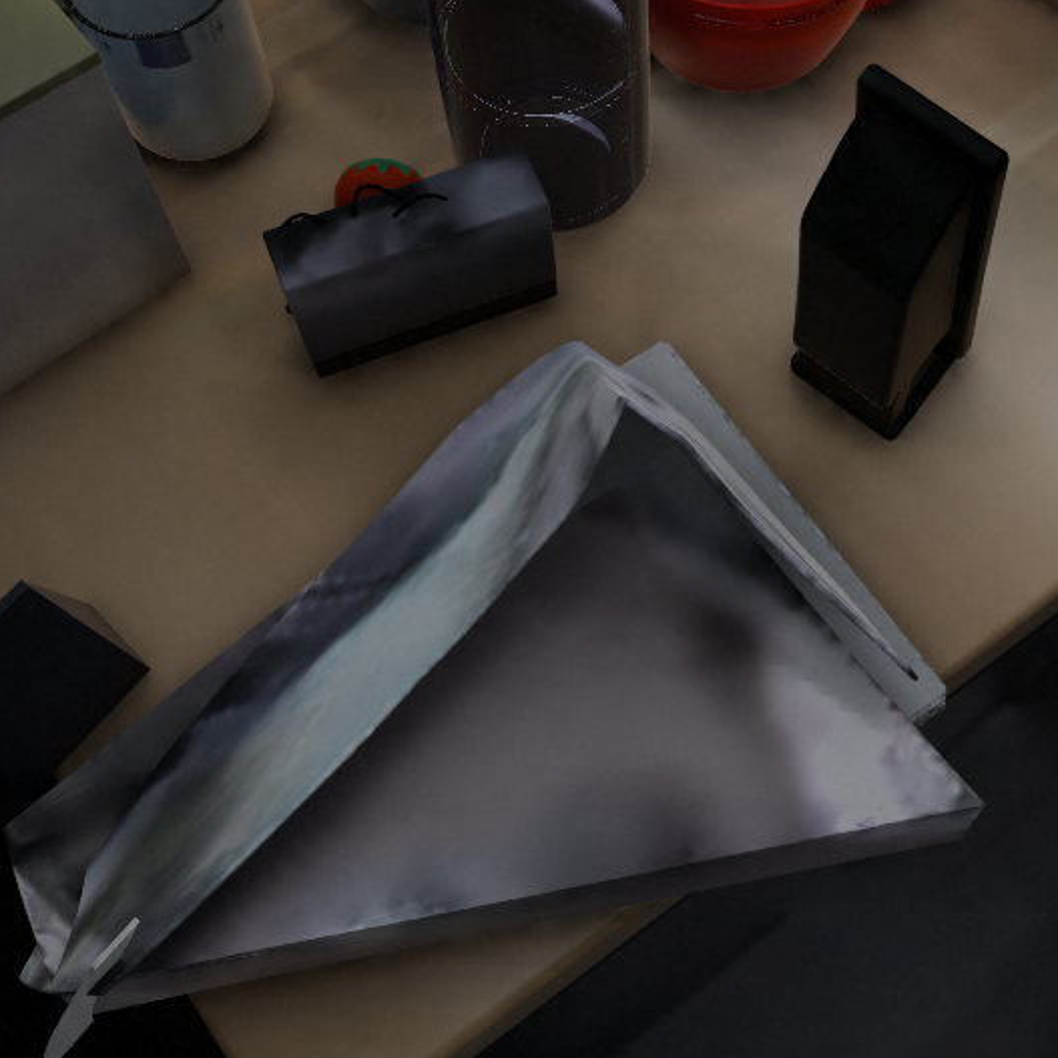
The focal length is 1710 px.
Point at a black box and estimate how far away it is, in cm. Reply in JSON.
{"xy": [330, 268], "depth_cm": 69.2}
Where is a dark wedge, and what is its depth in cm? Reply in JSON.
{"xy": [29, 651], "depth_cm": 61.3}
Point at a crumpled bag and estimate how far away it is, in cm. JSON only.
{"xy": [508, 462], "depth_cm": 68.1}
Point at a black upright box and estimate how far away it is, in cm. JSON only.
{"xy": [880, 195], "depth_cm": 62.3}
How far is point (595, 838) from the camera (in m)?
0.62
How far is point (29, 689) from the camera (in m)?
0.63
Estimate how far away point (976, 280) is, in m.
0.68
